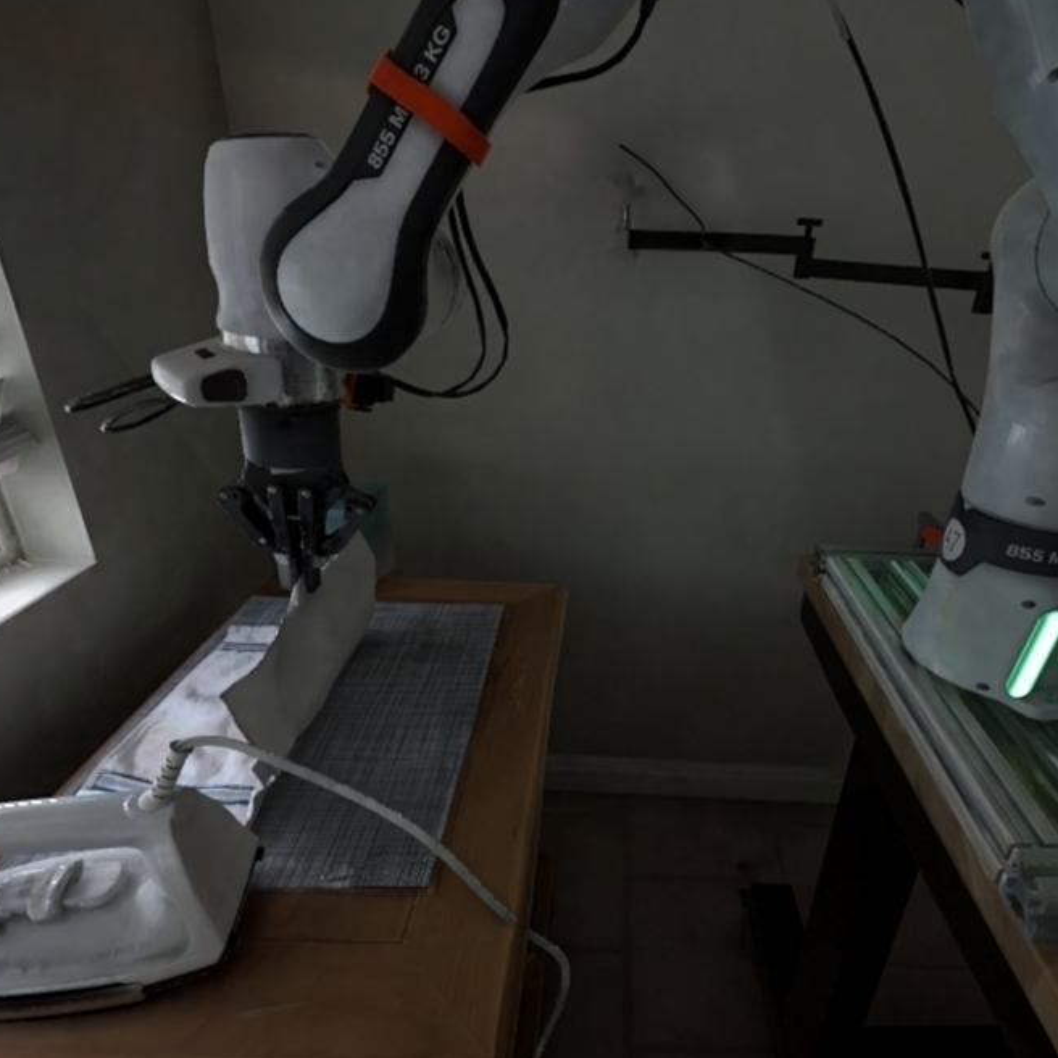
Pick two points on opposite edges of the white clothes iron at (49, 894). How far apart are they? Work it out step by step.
Real size ≈ 14.1 cm
Endpoints: (25, 801), (81, 1015)
Apparent size = √((81 - 25)² + (1015 - 801)²) = 221 px
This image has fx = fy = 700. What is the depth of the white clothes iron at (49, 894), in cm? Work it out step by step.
Depth = focal length · real size / apparent size = 700 · 14.1 / 221 = 44.7 cm
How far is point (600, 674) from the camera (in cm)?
136.7
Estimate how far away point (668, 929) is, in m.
1.213
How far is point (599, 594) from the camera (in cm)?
128.5
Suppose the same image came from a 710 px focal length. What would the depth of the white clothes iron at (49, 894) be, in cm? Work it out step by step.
Depth = focal length · real size / apparent size = 710 · 14.1 / 221 = 45.3 cm
